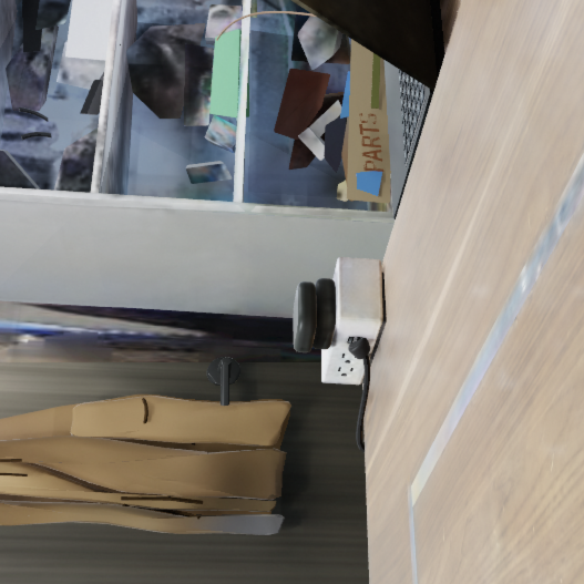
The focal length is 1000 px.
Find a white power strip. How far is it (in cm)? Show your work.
Location: (358, 310)
Edge pixels: (335, 318), (384, 326)
Apparent size = √((384 − 335)² + (326 − 318)²) = 50 px
Physical size ≈ 4.9 cm
Distance = focal length × physical size ÷ apparent size = 1000 × 4.9 ÷ 50 = 98.0 cm
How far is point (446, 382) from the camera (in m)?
0.700
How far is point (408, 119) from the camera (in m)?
1.059
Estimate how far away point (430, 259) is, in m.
0.768
